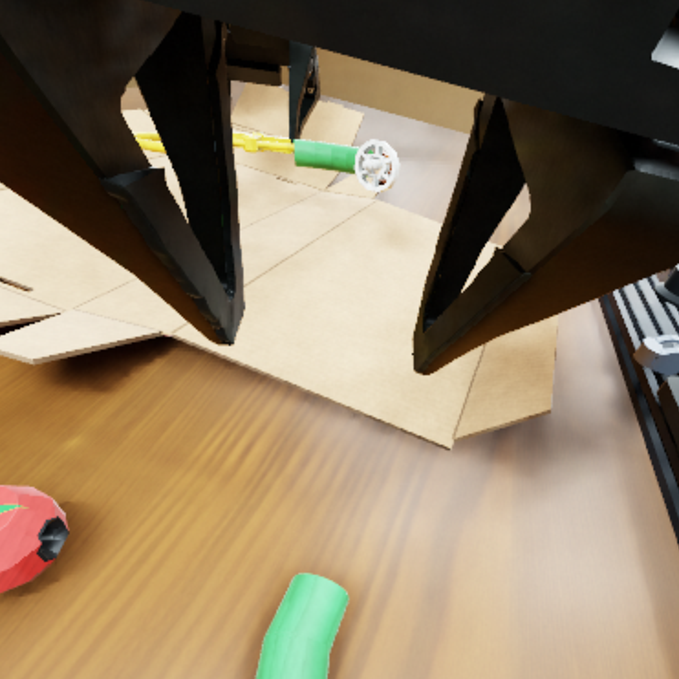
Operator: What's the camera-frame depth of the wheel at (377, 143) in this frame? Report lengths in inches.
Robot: 13.1 in
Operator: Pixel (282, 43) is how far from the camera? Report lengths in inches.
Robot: 17.3 in
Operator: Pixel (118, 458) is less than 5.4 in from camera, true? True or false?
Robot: false
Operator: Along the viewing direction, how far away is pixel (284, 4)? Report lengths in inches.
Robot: 1.5 in
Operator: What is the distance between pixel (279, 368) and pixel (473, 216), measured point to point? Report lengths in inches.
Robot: 6.0 in
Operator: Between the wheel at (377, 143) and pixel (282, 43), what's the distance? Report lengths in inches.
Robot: 6.7 in
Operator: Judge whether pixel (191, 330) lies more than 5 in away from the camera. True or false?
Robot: true
